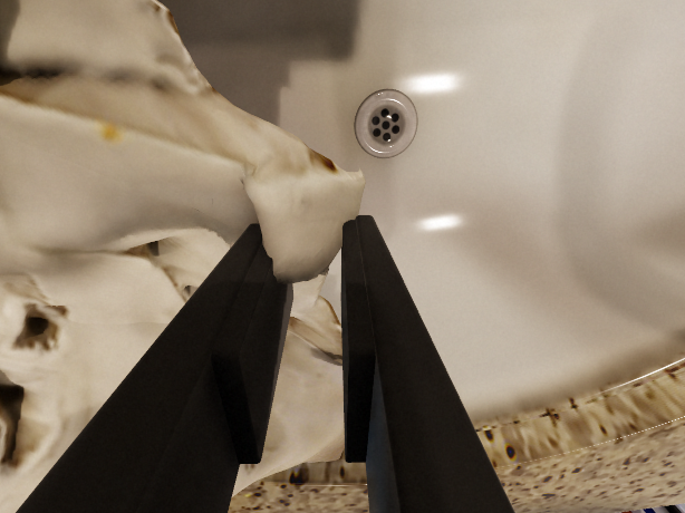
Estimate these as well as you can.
Relative to the camera, the point at column 206, row 99 sits at a depth of 7.0 cm.
Relative to the camera, the point at column 292, row 146 sits at a depth of 6.2 cm.
Relative to the camera, the point at column 227, row 218 sits at a depth of 6.4 cm.
Relative to the camera, the point at column 628, row 442 sits at a depth of 16.7 cm.
Relative to the camera, the point at column 462, row 123 sits at a depth of 24.0 cm.
Relative to the camera, the point at column 657, row 242 sits at a depth of 20.0 cm.
The point at column 533, row 429 has a depth from the camera of 18.4 cm.
